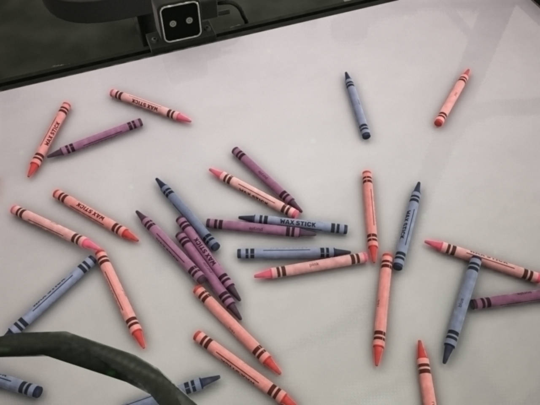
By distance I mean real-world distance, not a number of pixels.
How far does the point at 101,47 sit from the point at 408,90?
1.452 meters

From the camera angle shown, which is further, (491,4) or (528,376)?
(491,4)

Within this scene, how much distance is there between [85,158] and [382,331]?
0.307 m

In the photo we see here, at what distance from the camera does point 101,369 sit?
0.349ft

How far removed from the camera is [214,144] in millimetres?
506

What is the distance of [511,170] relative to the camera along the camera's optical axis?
0.490 meters

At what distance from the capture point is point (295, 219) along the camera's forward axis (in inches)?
17.64

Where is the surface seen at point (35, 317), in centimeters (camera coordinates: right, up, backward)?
(-17.7, -8.7, -39.8)

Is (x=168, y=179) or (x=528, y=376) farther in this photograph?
(x=168, y=179)

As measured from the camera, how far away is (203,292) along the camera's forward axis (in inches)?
16.04

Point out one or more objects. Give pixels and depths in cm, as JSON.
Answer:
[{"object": "blue crayon", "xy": [401, 248], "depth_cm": 43.1}, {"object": "red crayon", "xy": [138, 333], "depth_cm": 38.9}]

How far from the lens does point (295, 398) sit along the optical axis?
370mm

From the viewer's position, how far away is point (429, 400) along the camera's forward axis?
36.2 cm

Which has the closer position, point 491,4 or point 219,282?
point 219,282

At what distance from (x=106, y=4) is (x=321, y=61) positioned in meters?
0.738

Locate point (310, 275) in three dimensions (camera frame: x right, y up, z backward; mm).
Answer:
(32, -59, -425)

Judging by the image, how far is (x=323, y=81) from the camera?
55.8 centimetres

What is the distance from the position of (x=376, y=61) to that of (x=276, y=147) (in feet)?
0.544
